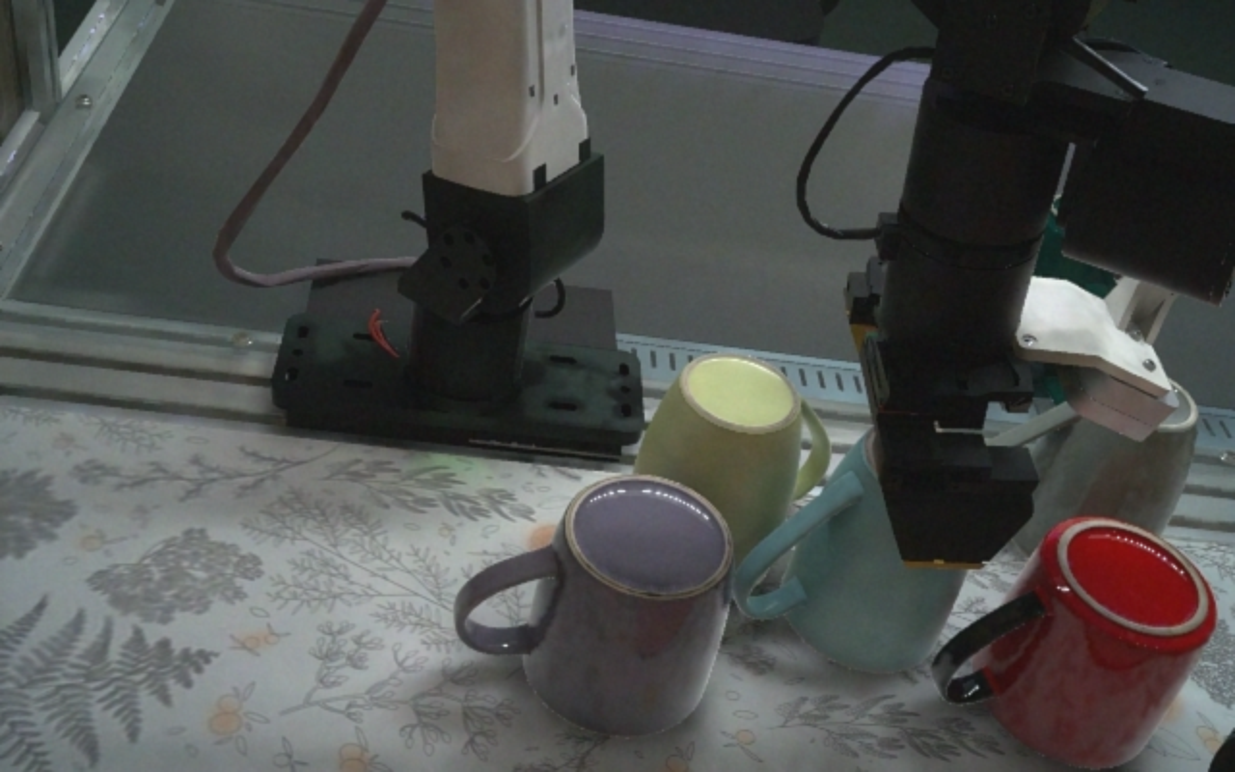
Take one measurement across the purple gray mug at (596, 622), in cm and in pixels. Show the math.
Real size ≈ 11.5 cm
Edges: (539, 698), (696, 492)
Size in the image = √((696 − 539)² + (698 − 492)²) = 259 px
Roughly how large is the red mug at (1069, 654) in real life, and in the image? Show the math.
Real size ≈ 11.6 cm
Edges: (1017, 741), (1145, 529)
Size in the image = √((1145 − 1017)² + (741 − 529)²) = 248 px
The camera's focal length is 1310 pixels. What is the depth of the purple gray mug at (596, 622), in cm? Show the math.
Distance from the camera = focal length × real size ÷ size in the image = 1310 × 11.5 ÷ 259 = 58.2 cm
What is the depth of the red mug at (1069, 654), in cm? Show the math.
Distance from the camera = focal length × real size ÷ size in the image = 1310 × 11.6 ÷ 248 = 61.3 cm
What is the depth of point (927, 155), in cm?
49.0
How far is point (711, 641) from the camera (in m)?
0.565
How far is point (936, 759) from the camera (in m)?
0.604
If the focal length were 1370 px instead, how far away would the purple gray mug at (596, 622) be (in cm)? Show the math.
Distance from the camera = focal length × real size ÷ size in the image = 1370 × 11.5 ÷ 259 = 60.8 cm
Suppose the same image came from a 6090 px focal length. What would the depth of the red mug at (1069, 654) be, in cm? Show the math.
Distance from the camera = focal length × real size ÷ size in the image = 6090 × 11.6 ÷ 248 = 284.9 cm
